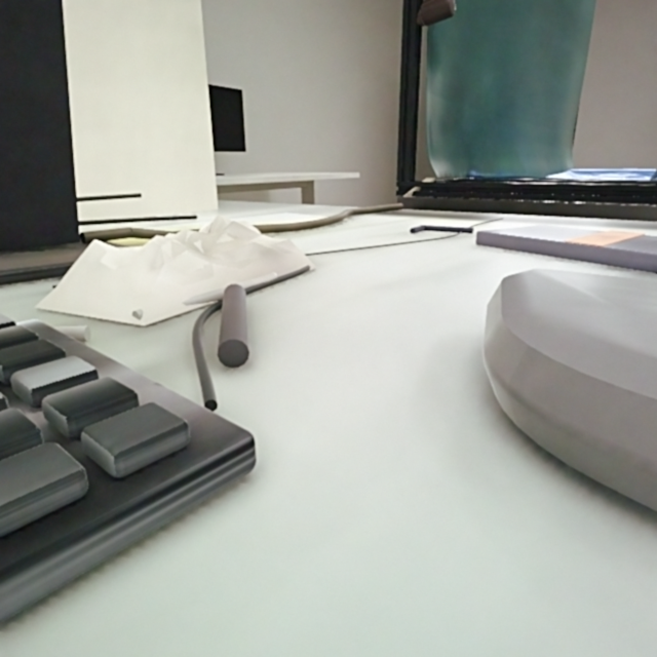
* **the flat case at (626,247) depth from viewpoint:** 29 centimeters
* **straight-line distance the crumpled wrapper at (194,263) to the dark cylinder at (228,353):** 9 centimeters
* **closer to camera (the crumpled wrapper at (194,263) vs the dark cylinder at (228,353)):** The dark cylinder
* **spatial distance the flat case at (626,247) to point (571,634):** 28 centimeters
* **further back: point (571,634) or point (409,402):** Point (409,402)
